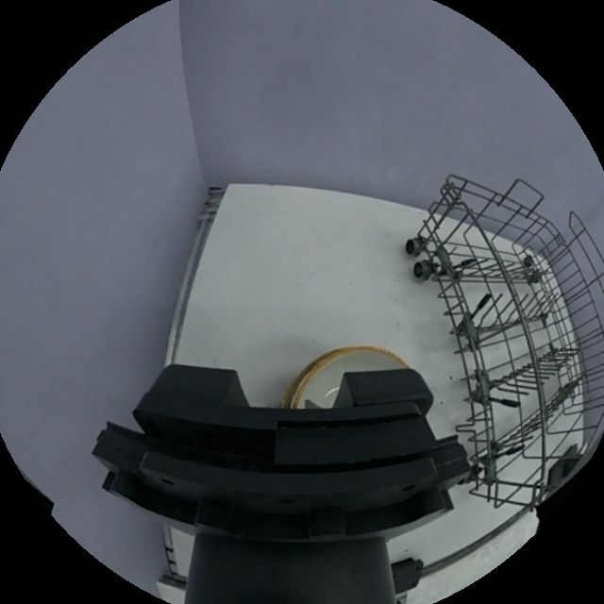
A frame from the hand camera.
What is the depth value of the grey wire dish rack at x=426, y=272? In millimeters, please. Answer in a sentence. The grey wire dish rack at x=426, y=272 appears at a camera distance of 324 millimeters.
Estimate the distance between the camera and the spot at pixel x=270, y=309. In millimeters, please. Answer in a sentence. The depth of the spot at pixel x=270, y=309 is 303 millimeters.
In this picture, how far from the camera is the spot at pixel x=306, y=169? In millimeters, please. Answer in a sentence. The distance between the lens and the spot at pixel x=306, y=169 is 394 millimeters.
Please report the distance between the lens and the spot at pixel x=323, y=174. In millimeters, please. Answer in a sentence. From the viewpoint of this photo, the spot at pixel x=323, y=174 is 403 millimeters away.
What's the camera depth reading for the spot at pixel x=134, y=451? In millimeters, please. Answer in a sentence. From the viewpoint of this photo, the spot at pixel x=134, y=451 is 30 millimeters away.
From where this photo was taken, how far away is the spot at pixel x=362, y=246? In millimeters, please. Answer in a sentence. The z-distance from the camera to the spot at pixel x=362, y=246 is 366 millimeters.
What is the distance between the camera and the spot at pixel x=55, y=271? In millimeters, please. Answer in a sentence. The distance between the lens and the spot at pixel x=55, y=271 is 101 millimeters.
Give me the depth of the spot at pixel x=335, y=251. In millimeters, please. Answer in a sentence. The range from the camera to the spot at pixel x=335, y=251 is 355 millimeters.
